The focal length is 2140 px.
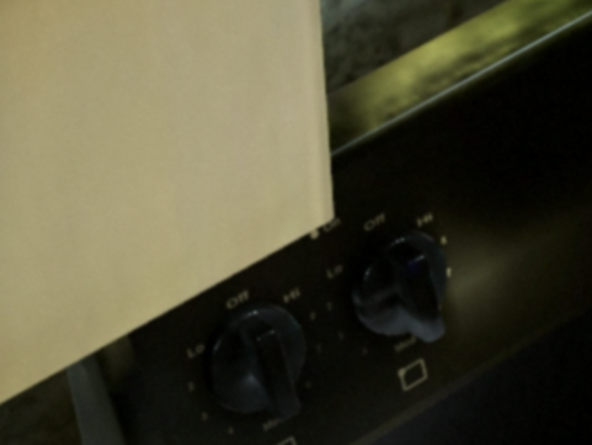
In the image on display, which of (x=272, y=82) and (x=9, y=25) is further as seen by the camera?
(x=272, y=82)

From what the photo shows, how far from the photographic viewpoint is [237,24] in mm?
466

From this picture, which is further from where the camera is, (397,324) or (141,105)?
(397,324)

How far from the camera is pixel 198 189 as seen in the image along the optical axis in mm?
489

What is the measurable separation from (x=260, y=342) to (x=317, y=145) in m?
0.375

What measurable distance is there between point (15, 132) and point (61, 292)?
0.051 m

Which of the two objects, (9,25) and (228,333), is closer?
(9,25)

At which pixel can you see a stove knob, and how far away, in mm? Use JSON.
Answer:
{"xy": [400, 298], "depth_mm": 922}

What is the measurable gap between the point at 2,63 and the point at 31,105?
1.5 centimetres

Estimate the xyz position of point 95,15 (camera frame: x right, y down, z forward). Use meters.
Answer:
(-0.041, -0.042, 0.439)

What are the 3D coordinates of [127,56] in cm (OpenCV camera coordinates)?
(-3.6, -3.5, 45.1)

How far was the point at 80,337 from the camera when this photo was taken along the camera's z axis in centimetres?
49.4

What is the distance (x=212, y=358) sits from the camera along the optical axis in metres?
0.884

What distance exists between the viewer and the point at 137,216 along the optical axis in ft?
1.581

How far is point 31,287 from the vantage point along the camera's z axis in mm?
474

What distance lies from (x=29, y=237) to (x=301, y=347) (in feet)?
1.477

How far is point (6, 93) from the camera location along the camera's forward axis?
436 millimetres

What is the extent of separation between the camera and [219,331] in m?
0.884
